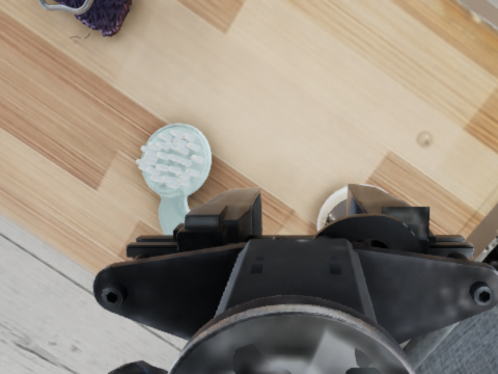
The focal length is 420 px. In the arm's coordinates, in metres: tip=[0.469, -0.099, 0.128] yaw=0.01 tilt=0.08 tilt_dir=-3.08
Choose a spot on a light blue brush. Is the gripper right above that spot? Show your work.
Light blue brush: at (184, 156)
Going straight down, the gripper lands at: (315, 170)
Gap right in the picture: about -0.072 m
Gap up in the picture: about 0.010 m
Picture right, in the arm's axes = (cos(yaw), sin(yaw)) = (cos(0.01), sin(0.01)) = (1.000, 0.010)
Picture up, in the arm's axes = (-sin(yaw), cos(yaw)) = (-0.010, 1.000)
Move = gap right * picture right + gap up * picture up = -0.072 * (1.000, 0.010) + 0.010 * (-0.010, 1.000) = (-0.072, 0.009) m
Target = tip + move = (0.469, -0.099) + (-0.072, 0.009) = (0.397, -0.090) m
Distance to move = sqrt((-0.072)^2 + 0.009^2) = 0.073 m
Lined up (within 0.02 m)? 0.073 >= 0.02, so no
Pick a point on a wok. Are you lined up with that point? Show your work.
Wok: at (68, 9)
Going straight down, the gripper lands at: (315, 170)
Gap right in the picture: about -0.111 m
Gap up in the picture: about 0.082 m
Picture right, in the arm's axes = (cos(yaw), sin(yaw)) = (cos(0.01), sin(0.01)) = (1.000, 0.010)
Picture up, in the arm's axes = (-sin(yaw), cos(yaw)) = (-0.010, 1.000)
Move = gap right * picture right + gap up * picture up = -0.111 * (1.000, 0.010) + 0.082 * (-0.010, 1.000) = (-0.112, 0.081) m
Target = tip + move = (0.469, -0.099) + (-0.112, 0.081) = (0.357, -0.018) m
Distance to move = sqrt((-0.112)^2 + 0.081^2) = 0.138 m
Lined up (within 0.02 m)? 0.138 >= 0.02, so no
